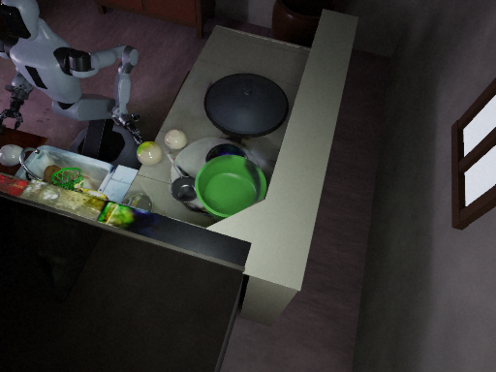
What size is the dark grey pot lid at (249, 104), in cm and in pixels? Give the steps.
Real size ≈ 52.8 cm
Edges: (207, 98), (285, 109)
Size in the image = √((285 − 207)² + (109 − 98)²) = 79 px
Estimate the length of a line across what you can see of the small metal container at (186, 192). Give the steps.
Real size ≈ 14.9 cm
Edges: (184, 176), (184, 202)
Size in the image = 202 − 176 = 26 px
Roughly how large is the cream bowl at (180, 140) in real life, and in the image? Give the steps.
Real size ≈ 13.4 cm
Edges: (164, 139), (186, 139)
Size in the image = 186 − 164 = 22 px
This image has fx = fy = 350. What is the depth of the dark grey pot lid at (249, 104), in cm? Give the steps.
Distance = focal length × real size ÷ size in the image = 350 × 52.8 ÷ 79 = 233.9 cm
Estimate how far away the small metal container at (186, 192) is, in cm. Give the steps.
Distance = focal length × real size ÷ size in the image = 350 × 14.9 ÷ 26 = 200.6 cm
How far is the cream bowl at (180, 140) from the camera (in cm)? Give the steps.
Distance = focal length × real size ÷ size in the image = 350 × 13.4 ÷ 22 = 213.2 cm
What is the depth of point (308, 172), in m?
1.753
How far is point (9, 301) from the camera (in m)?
1.386
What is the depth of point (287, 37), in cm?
315.6
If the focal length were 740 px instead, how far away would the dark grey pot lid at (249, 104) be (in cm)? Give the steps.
Distance = focal length × real size ÷ size in the image = 740 × 52.8 ÷ 79 = 494.6 cm
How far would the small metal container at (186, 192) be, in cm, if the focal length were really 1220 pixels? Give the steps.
Distance = focal length × real size ÷ size in the image = 1220 × 14.9 ÷ 26 = 699.2 cm
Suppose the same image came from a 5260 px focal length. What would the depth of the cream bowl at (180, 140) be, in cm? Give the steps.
Distance = focal length × real size ÷ size in the image = 5260 × 13.4 ÷ 22 = 3203.8 cm
